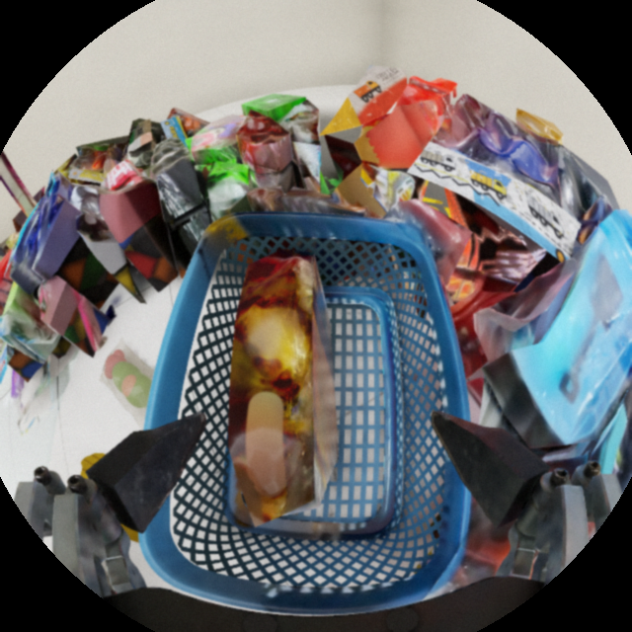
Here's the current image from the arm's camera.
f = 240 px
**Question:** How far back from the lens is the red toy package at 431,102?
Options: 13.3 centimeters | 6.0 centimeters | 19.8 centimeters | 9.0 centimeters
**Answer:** 19.8 centimeters

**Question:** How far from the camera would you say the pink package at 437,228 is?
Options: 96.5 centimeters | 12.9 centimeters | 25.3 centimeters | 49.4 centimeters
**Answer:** 25.3 centimeters

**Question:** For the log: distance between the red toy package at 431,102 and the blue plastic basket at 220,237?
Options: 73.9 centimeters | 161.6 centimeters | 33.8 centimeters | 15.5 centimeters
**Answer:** 33.8 centimeters

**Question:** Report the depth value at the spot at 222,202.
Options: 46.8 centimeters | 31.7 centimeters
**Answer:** 31.7 centimeters

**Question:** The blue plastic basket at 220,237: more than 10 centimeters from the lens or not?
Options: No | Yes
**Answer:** Yes

